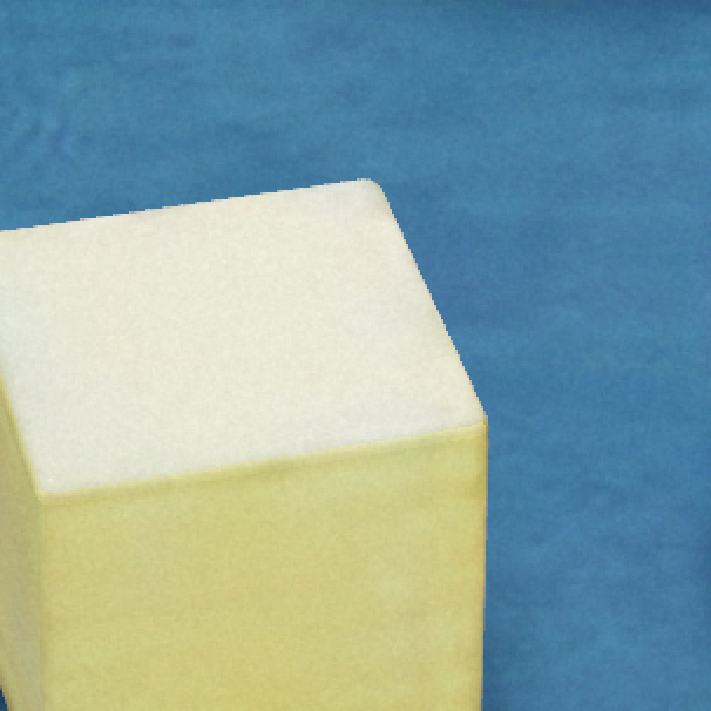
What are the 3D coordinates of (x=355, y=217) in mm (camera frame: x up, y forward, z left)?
(23, 899, 0)

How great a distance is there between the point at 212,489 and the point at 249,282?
1.95 inches

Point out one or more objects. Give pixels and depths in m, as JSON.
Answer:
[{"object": "yellow cube", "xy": [167, 493], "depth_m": 0.845}]

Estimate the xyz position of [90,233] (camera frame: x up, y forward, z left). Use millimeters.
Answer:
(20, 895, 43)

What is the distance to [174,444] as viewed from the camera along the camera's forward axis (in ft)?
2.785

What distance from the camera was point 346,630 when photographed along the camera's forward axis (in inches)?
34.25

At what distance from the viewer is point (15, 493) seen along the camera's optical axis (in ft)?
2.832

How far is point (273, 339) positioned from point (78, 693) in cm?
6.4

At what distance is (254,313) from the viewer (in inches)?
34.53

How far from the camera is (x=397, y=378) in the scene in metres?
0.863

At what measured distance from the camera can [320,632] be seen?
34.21 inches

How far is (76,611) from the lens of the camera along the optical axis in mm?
854

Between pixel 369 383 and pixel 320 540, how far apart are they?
26mm

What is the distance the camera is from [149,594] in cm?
85.6

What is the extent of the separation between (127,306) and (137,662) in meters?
0.058
